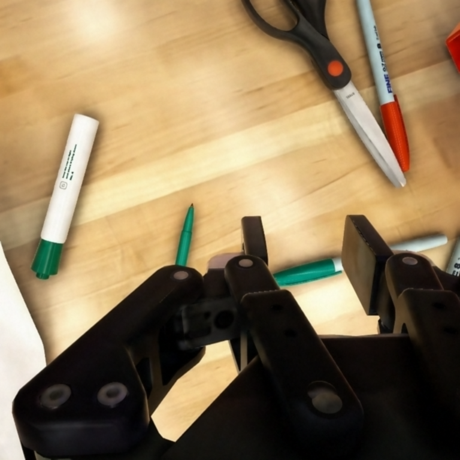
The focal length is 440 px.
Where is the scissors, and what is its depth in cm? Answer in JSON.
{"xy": [331, 60], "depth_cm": 31.6}
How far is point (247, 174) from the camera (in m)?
0.33
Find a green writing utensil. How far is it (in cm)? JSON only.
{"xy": [182, 241], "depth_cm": 32.4}
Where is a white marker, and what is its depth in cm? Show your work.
Position in the image: (64, 209)
Opposite edges: (52, 241), (87, 116)
Span in pixels = sqrt((87 - 52)**2 + (241 - 116)**2) = 130 px
True span ~ 9.1 cm
Distance = focal length * true span / span in pixels = 440 * 9.1 / 130 = 30.8 cm
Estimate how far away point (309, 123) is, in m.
0.33
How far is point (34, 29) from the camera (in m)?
0.32
